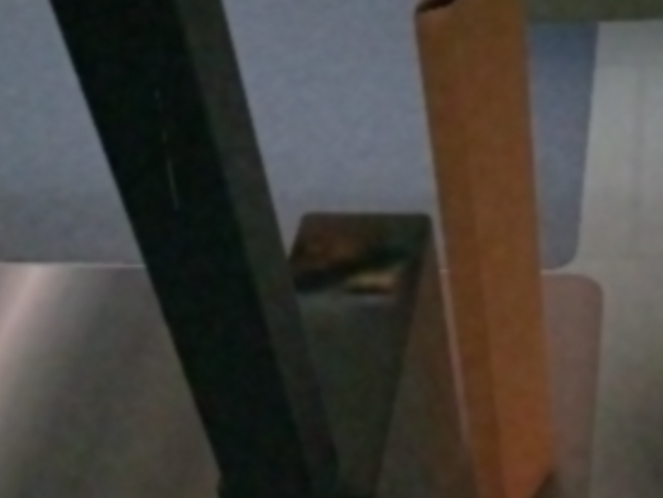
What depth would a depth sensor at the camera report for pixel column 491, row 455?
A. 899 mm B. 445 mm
A. 899 mm

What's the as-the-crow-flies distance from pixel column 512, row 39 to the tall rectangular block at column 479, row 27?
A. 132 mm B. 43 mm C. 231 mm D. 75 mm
B. 43 mm

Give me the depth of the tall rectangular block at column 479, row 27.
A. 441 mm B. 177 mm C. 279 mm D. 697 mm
D. 697 mm

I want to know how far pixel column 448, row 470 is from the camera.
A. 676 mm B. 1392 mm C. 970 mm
C. 970 mm

